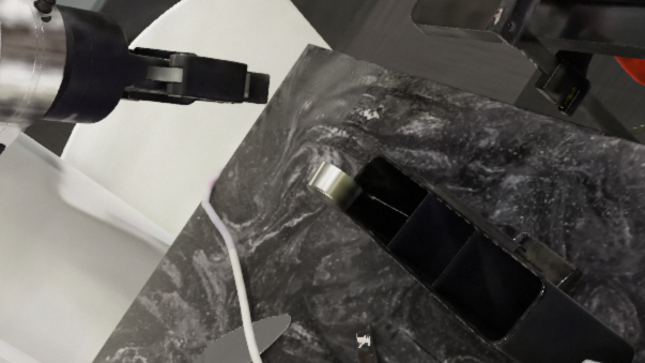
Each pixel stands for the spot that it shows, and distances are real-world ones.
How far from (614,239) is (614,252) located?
0.039 ft

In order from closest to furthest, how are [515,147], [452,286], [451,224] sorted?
[452,286], [451,224], [515,147]

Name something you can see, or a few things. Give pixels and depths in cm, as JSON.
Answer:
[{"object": "short silver cylinder", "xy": [329, 184], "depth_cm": 101.2}]

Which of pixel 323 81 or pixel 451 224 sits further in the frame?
pixel 323 81

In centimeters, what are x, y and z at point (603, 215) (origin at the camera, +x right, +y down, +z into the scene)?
(22.2, 2.7, 99.6)

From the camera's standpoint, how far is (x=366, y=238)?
1.187 m

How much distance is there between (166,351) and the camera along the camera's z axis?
1318 millimetres

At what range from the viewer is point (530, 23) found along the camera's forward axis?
1174 millimetres

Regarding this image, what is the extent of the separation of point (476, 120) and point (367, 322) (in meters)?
0.217

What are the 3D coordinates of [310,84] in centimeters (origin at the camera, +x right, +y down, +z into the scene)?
(-1.4, -11.1, 140.5)

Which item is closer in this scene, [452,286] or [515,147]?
[452,286]

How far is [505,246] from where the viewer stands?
88.6 cm

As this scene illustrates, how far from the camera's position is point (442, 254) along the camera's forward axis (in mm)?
1003

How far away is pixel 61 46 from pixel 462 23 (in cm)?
59.4

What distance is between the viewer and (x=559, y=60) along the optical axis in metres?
1.168

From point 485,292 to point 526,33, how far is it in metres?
0.304

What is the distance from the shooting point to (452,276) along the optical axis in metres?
0.923

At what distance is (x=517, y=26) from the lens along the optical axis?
3.706 feet
